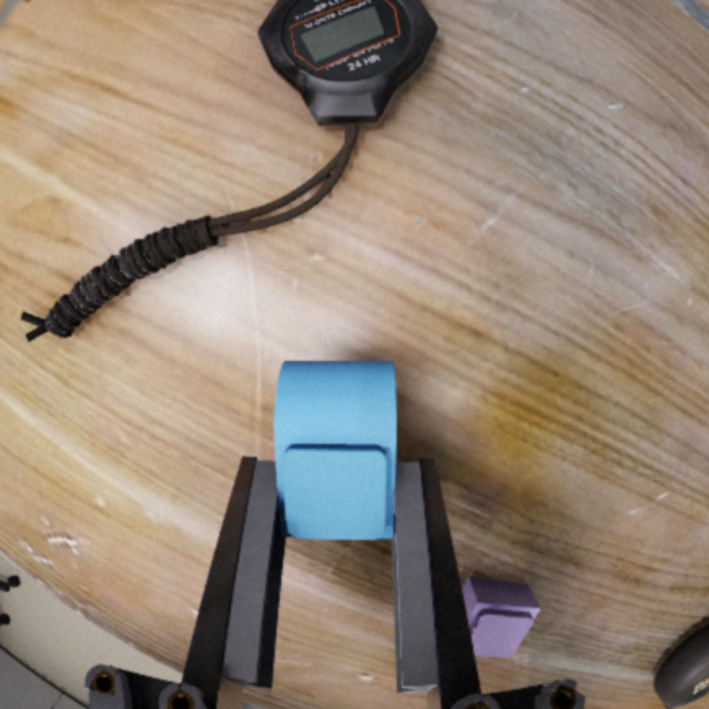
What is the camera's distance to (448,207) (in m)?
0.150

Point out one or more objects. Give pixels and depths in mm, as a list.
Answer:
- black stopwatch [369,20]: 123 mm
- black tape measure [691,662]: 159 mm
- black braided strap [195,238]: 143 mm

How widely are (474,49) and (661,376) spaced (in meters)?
0.160

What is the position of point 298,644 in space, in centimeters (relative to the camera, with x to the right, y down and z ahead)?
(-2.9, 14.6, 18.3)

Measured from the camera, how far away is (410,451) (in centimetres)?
16.4

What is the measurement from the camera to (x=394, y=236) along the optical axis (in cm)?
15.2

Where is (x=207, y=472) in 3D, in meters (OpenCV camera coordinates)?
(-0.061, 0.049, 0.168)

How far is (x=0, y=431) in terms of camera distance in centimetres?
17.0

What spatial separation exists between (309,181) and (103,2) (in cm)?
15.3

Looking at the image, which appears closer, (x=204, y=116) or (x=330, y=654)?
(x=204, y=116)

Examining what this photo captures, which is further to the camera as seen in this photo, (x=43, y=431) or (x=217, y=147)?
(x=43, y=431)

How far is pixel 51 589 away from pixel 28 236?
197mm

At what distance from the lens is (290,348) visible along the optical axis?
15.9 cm

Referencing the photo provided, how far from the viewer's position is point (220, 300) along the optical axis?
0.516 ft

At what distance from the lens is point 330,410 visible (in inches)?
4.34

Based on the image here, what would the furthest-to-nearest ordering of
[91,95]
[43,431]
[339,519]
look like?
1. [43,431]
2. [91,95]
3. [339,519]

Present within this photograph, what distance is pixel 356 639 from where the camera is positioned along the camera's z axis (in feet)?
0.594

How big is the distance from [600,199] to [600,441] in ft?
0.333
